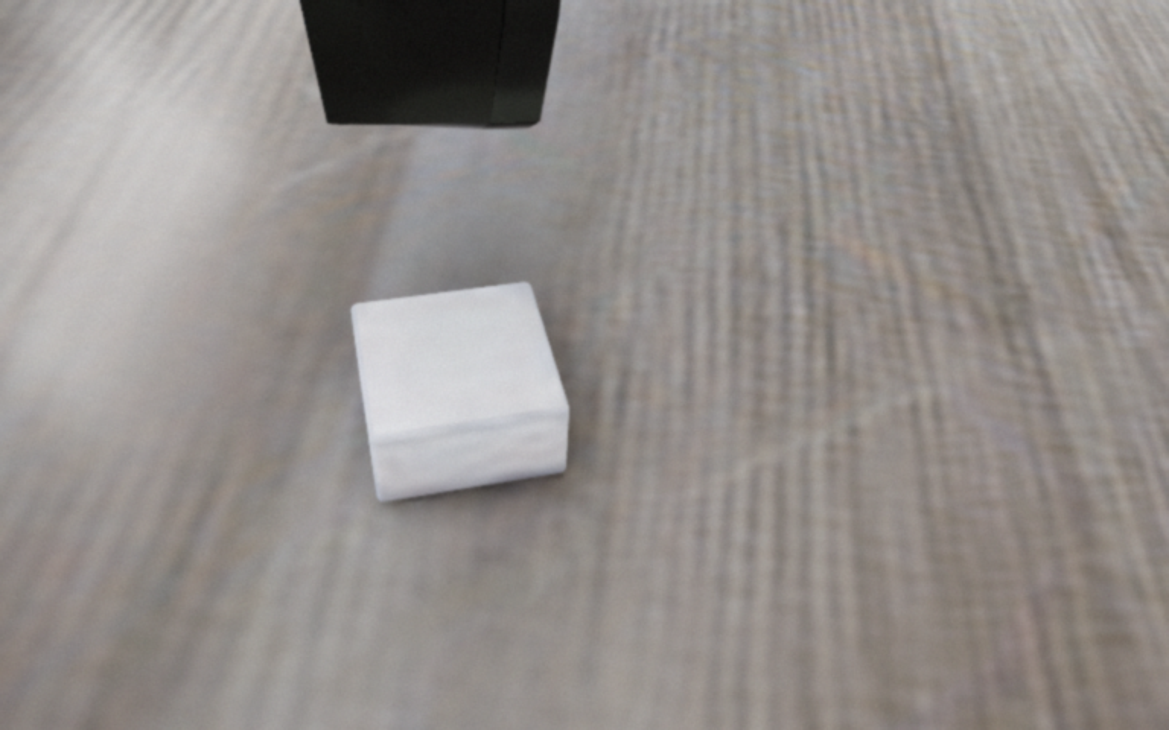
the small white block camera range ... 166 mm
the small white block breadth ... 29 mm
